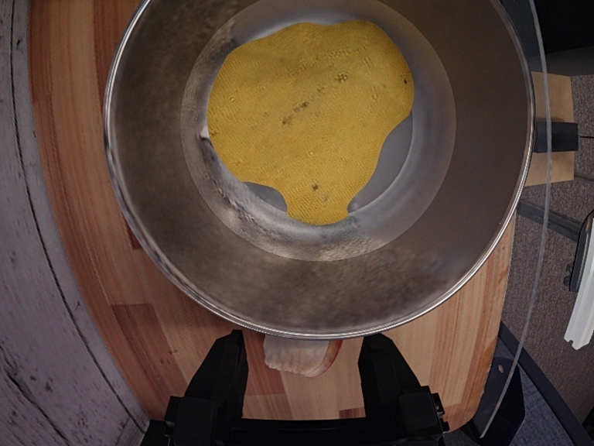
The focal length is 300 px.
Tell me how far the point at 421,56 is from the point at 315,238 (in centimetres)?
8.2

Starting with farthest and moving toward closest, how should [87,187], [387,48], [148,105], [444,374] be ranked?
[444,374], [87,187], [387,48], [148,105]

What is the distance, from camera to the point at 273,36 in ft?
0.32

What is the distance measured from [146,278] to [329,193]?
0.10 meters

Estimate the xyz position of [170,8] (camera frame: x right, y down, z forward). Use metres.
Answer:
(-0.034, -0.057, 0.062)

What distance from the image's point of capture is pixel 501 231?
0.241 feet

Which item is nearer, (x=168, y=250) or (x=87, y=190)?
(x=168, y=250)

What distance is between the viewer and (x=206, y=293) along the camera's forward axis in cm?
8.1

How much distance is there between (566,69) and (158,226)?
645mm

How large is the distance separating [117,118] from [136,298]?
109mm

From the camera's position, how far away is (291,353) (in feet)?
0.39

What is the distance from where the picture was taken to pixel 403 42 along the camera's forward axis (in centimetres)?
9.5

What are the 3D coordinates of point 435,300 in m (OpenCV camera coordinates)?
(0.040, 0.022, 0.080)

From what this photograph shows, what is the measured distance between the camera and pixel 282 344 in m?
0.12

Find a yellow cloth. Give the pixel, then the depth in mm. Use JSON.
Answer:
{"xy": [302, 145], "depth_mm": 111}

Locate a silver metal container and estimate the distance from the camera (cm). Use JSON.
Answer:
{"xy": [475, 57], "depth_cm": 7.4}

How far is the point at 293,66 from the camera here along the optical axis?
0.10 metres

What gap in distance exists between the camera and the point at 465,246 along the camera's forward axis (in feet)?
0.27

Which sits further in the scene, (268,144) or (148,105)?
(268,144)
